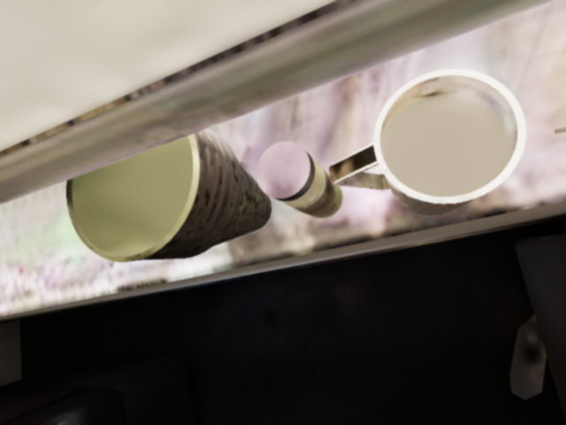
* **the surface at [421, 251] depth beyond the mug seen at [427, 171] (mm):** 814
* **shallower of the surface at [401, 340] and the surface at [418, 152]:** surface at [418, 152]
* **more distant: the surface at [259, 298] or the surface at [377, 363]:** surface at [259, 298]
* **more remote of the surface at [247, 414] and the surface at [454, 328]:** surface at [247, 414]
* **the surface at [247, 414]–the mug seen at [427, 171] distance (mm):** 1268
